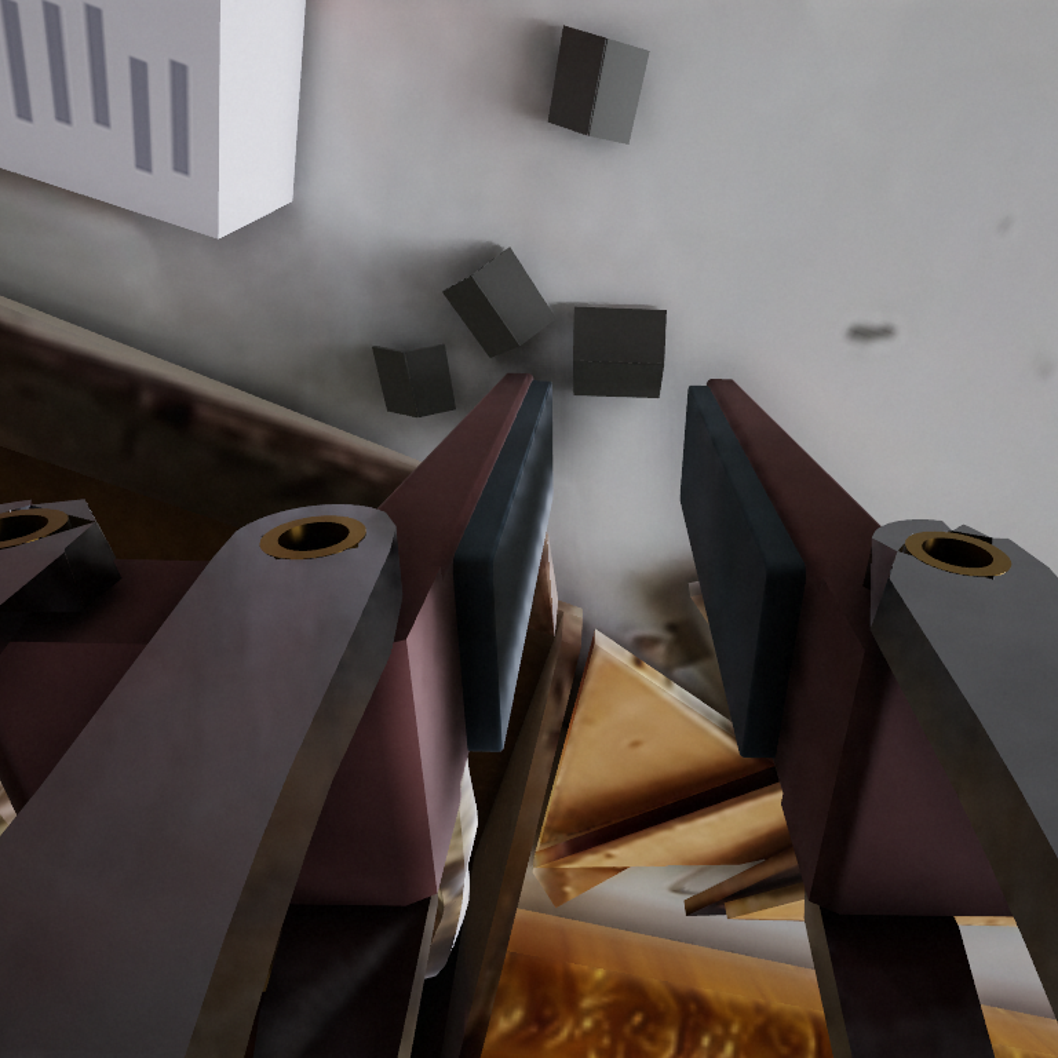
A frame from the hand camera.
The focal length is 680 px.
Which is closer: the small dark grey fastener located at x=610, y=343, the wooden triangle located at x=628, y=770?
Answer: The small dark grey fastener.
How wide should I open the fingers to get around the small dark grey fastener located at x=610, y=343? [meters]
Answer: 0.014m.
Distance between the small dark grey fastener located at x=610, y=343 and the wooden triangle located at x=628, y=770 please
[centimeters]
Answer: 9.9cm.
